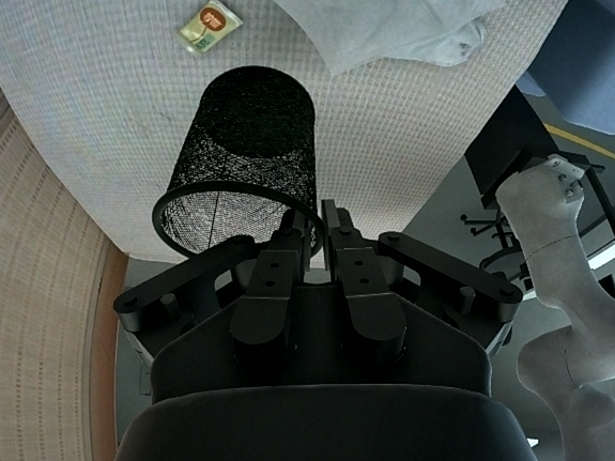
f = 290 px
- farther object (the yellow candy packet seen at [203, 36] | the spot at [508, 296]): The yellow candy packet seen at [203, 36]
- the yellow candy packet seen at [203, 36] ↔ the spot at [507, 191] distance: 51.8 centimetres
- the spot at [403, 281] distance from the black mesh pen holder seen at [241, 123]: 10.3 centimetres
- the spot at [564, 362] distance from the spot at [553, 235]: 20.4 centimetres
- nearest pick (the spot at [564, 362], the black mesh pen holder seen at [241, 123]): The black mesh pen holder seen at [241, 123]
- direct distance the spot at [579, 274]–the spot at [476, 144]: 33.0 centimetres
- which nearer the spot at [579, 274] vs the spot at [507, 191]: The spot at [579, 274]
